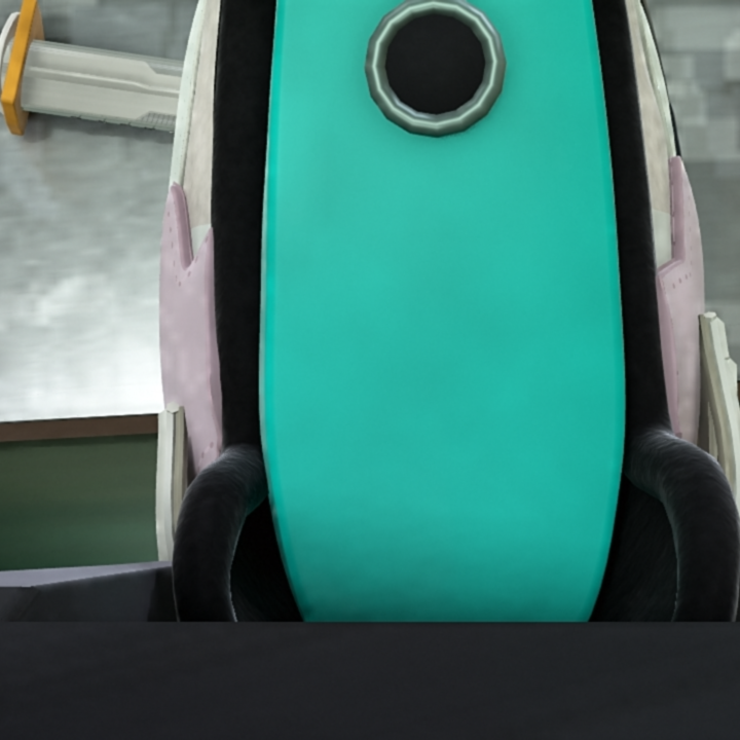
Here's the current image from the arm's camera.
Looking at the image, does the syringe at (x=37, y=64) sit to the right of the end effector? Answer yes or no. No
How much farther forward along the gripper's axis is the syringe at (x=37, y=64) than the fingertips? Tell me briefly. Roughly 16.1 cm ahead of the tips.
